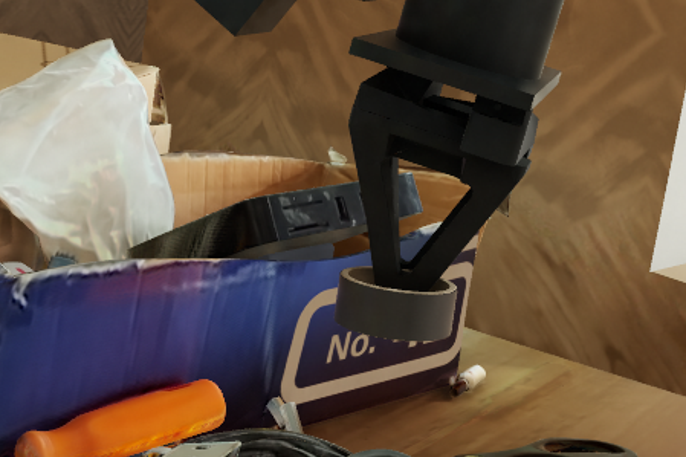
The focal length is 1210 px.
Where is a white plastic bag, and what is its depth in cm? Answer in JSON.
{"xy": [66, 185], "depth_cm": 63.3}
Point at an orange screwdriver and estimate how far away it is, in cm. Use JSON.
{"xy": [81, 447], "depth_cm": 49.9}
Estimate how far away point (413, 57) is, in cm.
40.8
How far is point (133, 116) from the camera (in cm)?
64.2
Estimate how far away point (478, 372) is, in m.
0.738
